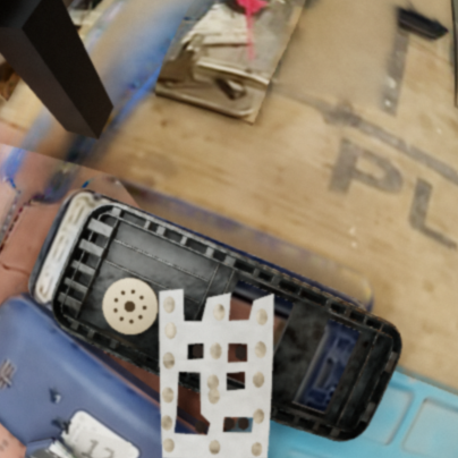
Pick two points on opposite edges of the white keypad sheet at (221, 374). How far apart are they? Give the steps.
True size ≈ 3.3 cm
Opposite edges: (159, 374), (272, 374)
Size in the image = 272 - 159 = 113 px
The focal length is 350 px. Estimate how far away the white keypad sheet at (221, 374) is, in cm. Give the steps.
Depth = focal length * true size / size in the image = 350 * 3.3 / 113 = 10.2 cm
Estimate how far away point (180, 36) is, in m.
0.12
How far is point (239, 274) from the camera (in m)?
0.11
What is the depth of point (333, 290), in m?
0.11
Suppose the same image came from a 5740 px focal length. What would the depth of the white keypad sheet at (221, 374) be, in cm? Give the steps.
Depth = focal length * true size / size in the image = 5740 * 3.3 / 113 = 167.6 cm
